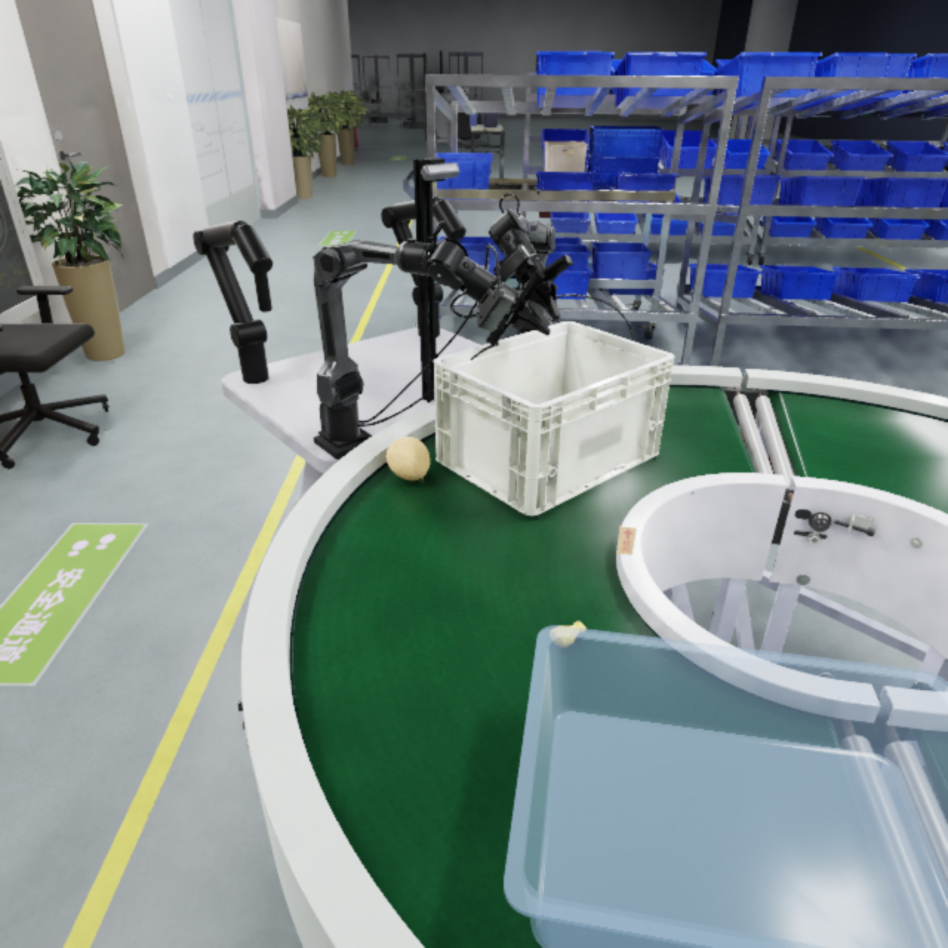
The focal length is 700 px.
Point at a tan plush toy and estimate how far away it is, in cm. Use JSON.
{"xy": [412, 452], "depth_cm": 138.2}
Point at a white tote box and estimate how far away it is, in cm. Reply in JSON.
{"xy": [495, 424], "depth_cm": 130.5}
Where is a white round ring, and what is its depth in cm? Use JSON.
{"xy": [867, 563], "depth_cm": 136.2}
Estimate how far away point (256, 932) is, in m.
1.433
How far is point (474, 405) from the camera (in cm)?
130.3
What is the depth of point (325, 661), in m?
0.986
